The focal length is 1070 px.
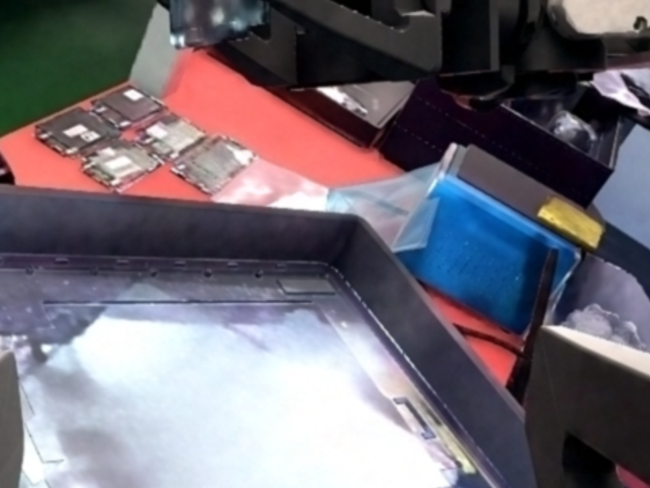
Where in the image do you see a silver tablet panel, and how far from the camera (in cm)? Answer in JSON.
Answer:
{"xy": [273, 419], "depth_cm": 42.8}

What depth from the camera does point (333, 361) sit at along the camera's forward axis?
48.2 centimetres

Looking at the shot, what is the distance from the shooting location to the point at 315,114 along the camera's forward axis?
46.71 inches

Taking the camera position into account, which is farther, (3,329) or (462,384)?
(462,384)

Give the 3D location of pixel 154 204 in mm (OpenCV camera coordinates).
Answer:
(-78, -18, 486)

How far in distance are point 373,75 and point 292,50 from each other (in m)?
0.04

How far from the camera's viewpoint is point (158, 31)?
102.8 centimetres

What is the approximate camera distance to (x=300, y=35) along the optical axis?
43.3 centimetres

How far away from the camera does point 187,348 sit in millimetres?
439

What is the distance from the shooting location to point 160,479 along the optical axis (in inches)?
14.61

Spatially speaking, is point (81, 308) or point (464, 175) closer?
point (81, 308)

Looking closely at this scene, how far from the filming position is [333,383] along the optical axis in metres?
0.47

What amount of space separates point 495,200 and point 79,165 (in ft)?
1.19

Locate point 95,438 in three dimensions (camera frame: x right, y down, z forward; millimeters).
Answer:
(-81, 68, 372)

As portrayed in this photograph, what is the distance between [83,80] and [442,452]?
0.67 metres

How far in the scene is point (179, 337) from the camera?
0.44 m

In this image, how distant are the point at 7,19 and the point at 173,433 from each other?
0.76 m

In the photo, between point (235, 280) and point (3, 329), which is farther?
point (235, 280)
